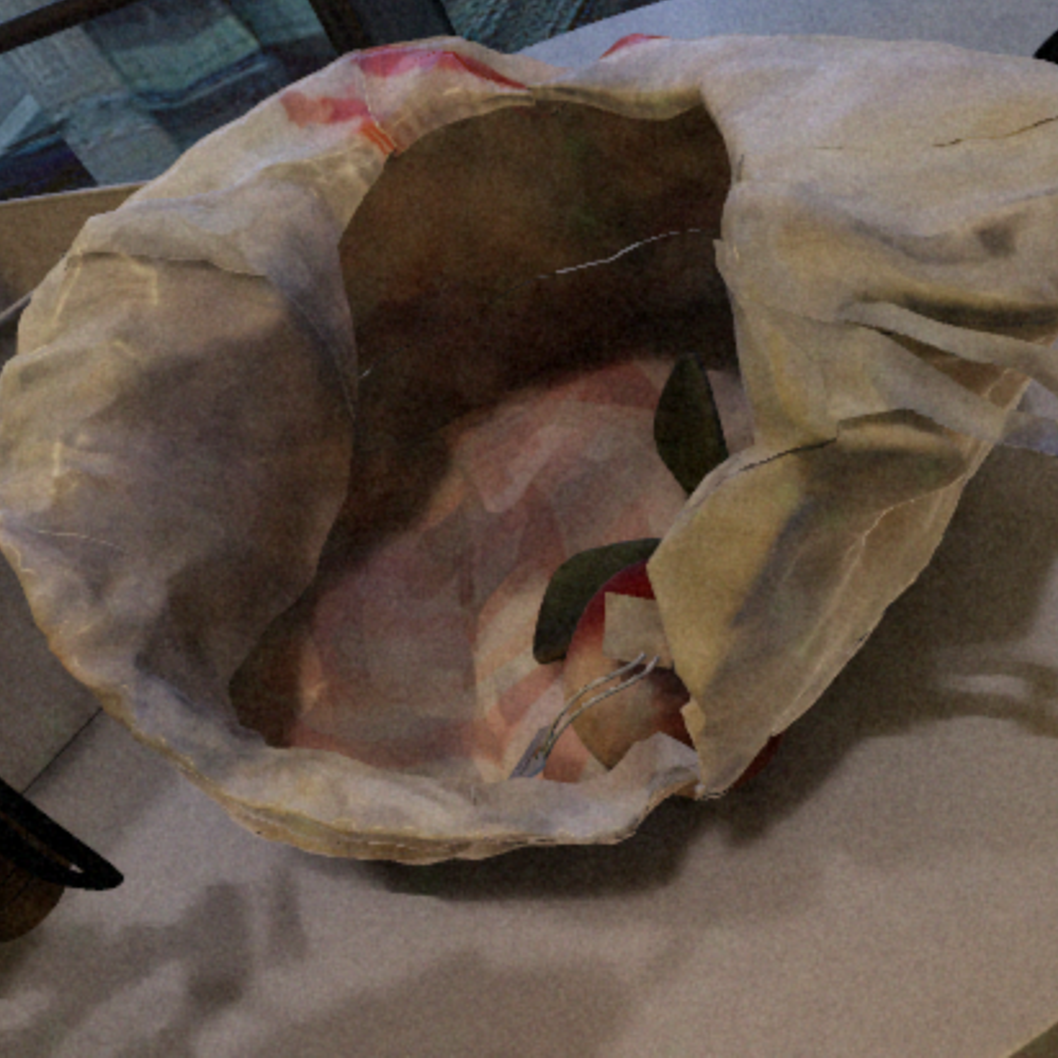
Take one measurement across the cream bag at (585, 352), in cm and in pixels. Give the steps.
Physical span ≈ 25.2 cm
Edges: (585, 64), (585, 844)
Apparent span = 844 − 64 = 780 px
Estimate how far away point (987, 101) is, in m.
0.218
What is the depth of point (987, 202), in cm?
19.6
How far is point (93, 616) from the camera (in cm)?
30.0
